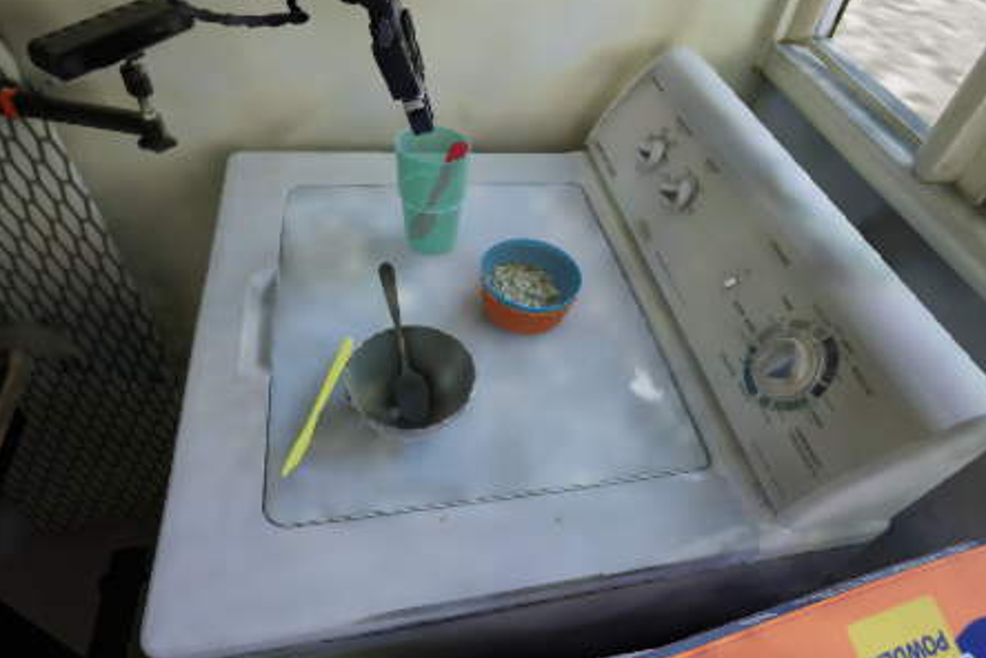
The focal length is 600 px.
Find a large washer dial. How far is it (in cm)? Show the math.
Position in the image: (791, 359)
Endpoints: (786, 334), (786, 395)
Apparent size = 395 - 334 = 61 px
Actual size: about 6.0 cm
Distance = focal length * actual size / apparent size = 600 * 6.0 / 61 = 59.0 cm
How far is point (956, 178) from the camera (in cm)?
72.7
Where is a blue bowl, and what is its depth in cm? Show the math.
Position in the image: (571, 283)
Endpoints: (482, 275), (581, 275)
Apparent size = 581 - 482 = 99 px
Actual size: about 11.7 cm
Distance = focal length * actual size / apparent size = 600 * 11.7 / 99 = 70.9 cm
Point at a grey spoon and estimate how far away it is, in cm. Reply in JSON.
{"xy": [411, 394], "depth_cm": 61.0}
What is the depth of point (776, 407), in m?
0.59
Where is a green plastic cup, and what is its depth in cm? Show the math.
Position in the image: (425, 178)
Endpoints: (398, 191), (465, 191)
Apparent size = 465 - 398 = 67 px
Actual size: about 7.9 cm
Distance = focal length * actual size / apparent size = 600 * 7.9 / 67 = 70.7 cm
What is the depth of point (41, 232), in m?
0.87
